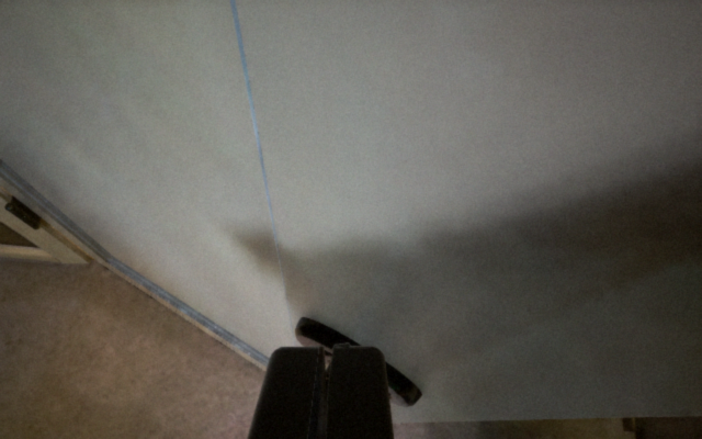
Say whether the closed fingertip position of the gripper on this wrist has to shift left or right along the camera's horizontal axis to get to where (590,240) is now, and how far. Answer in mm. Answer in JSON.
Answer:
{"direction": "right", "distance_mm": 35}

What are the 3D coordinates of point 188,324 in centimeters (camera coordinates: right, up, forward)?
(-32.5, -20.9, 115.6)

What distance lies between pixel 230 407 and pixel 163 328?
206 millimetres

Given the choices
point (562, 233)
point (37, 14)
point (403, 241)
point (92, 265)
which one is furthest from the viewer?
point (92, 265)

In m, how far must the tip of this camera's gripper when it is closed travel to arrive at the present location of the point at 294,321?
0.225

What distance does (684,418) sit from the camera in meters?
0.969

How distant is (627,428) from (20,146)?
114.6 centimetres

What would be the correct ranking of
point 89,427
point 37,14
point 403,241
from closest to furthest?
point 403,241, point 37,14, point 89,427

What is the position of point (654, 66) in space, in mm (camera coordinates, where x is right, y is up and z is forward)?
(25, 13, 48)

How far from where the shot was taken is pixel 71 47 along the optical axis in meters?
0.172

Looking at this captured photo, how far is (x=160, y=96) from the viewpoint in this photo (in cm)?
16.5

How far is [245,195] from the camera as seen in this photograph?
0.203m

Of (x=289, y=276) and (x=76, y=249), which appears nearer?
(x=289, y=276)

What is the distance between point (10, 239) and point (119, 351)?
11.45 inches

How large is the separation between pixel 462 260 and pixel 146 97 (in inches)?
4.47

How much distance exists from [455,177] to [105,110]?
0.554 ft

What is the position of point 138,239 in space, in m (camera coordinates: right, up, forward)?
(-0.192, -0.018, 0.523)

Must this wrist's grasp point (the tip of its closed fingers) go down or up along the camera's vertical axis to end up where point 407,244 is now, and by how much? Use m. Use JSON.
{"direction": "up", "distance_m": 0.021}

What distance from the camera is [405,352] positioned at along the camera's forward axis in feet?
0.687

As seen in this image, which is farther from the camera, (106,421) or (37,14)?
(106,421)

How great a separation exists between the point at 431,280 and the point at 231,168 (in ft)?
0.283

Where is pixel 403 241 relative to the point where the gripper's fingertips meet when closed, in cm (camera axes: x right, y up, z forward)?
(1.4, 2.2, 3.6)

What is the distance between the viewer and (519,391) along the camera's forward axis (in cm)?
16.5

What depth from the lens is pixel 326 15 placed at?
0.067 m

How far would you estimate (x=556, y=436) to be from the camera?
113.3 cm

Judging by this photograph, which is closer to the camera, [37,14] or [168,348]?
[37,14]

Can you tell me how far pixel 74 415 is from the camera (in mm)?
1086
